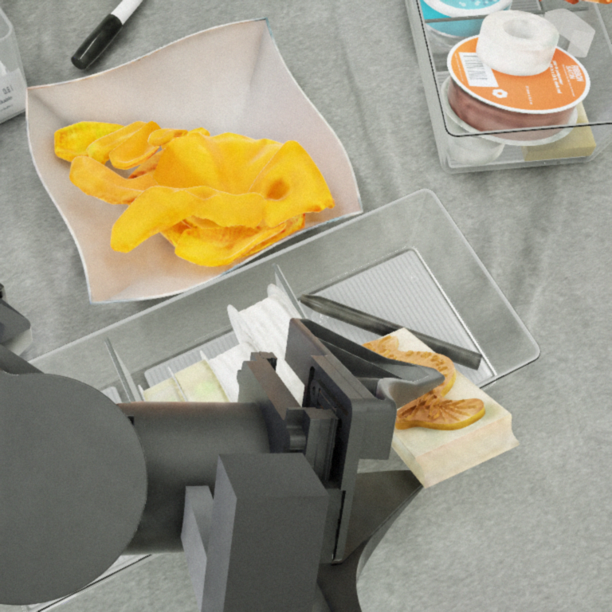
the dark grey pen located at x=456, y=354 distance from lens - 47.4 cm
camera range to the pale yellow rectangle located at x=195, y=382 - 40.0 cm
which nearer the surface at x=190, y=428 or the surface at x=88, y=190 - the surface at x=190, y=428
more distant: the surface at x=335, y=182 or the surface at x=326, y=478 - the surface at x=335, y=182
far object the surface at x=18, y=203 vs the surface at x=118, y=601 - the surface at x=18, y=203
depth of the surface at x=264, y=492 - 19.6 cm
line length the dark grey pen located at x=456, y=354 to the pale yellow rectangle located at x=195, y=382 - 17.0 cm
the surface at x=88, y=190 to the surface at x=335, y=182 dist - 15.7 cm
